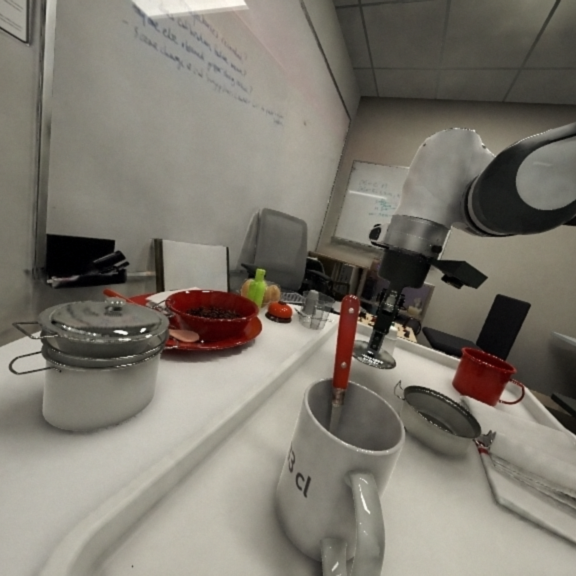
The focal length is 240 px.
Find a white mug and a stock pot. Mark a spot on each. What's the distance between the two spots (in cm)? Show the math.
White mug: at (328, 495), depth ≈ 16.2 cm
Stock pot: at (109, 393), depth ≈ 22.1 cm
Difference in the image plane ≈ 19.9 cm
Depth difference = 22.1 - 16.2 = 5.9 cm
Distance = √(difference in the image plane² + depth difference²) = √(19.9² + 5.9²) = 20.8 cm
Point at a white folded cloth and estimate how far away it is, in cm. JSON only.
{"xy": [558, 482], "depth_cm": 28.2}
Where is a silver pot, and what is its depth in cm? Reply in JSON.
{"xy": [458, 427], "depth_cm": 35.3}
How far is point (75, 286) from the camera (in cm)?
86.6
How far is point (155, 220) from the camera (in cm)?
113.9
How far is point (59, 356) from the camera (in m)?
0.203
